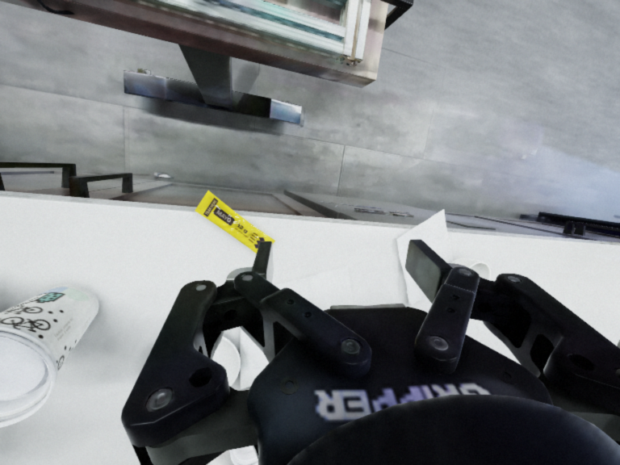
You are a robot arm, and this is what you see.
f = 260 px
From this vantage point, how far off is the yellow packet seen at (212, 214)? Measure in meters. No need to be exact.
0.33 metres or so.
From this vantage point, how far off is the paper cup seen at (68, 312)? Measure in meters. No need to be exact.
0.27 metres or so.
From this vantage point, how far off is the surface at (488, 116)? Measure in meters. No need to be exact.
1.43 metres or so.
